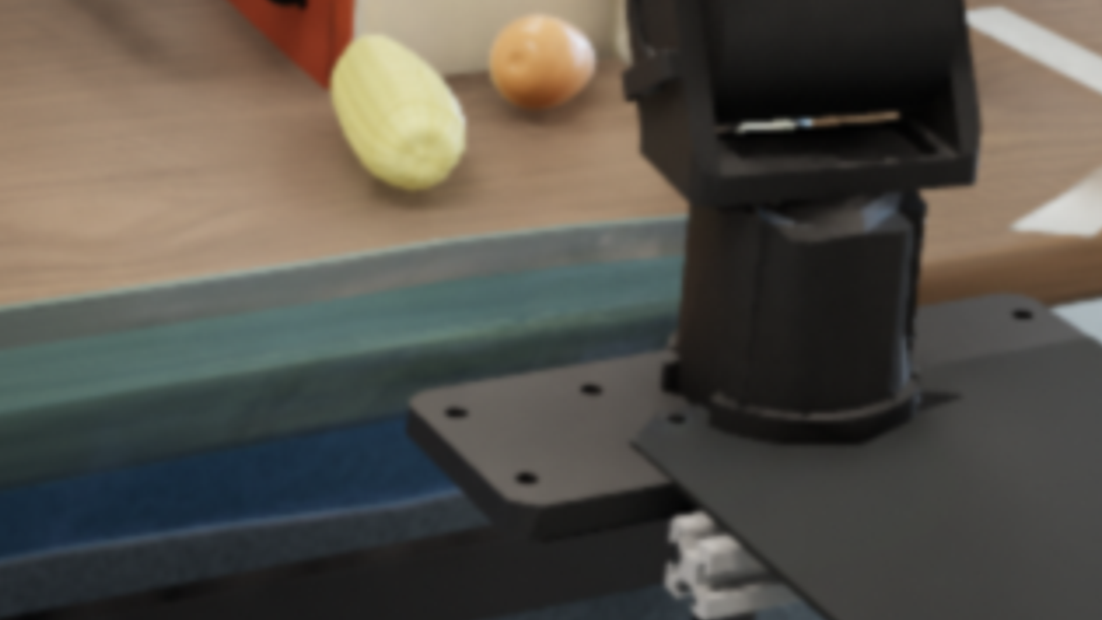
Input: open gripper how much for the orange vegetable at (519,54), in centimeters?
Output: 3 cm.
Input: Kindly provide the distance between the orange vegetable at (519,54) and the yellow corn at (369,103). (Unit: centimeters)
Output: 8 cm.
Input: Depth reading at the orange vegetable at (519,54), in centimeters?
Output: 118 cm.
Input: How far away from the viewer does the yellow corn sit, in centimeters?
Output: 112 cm.
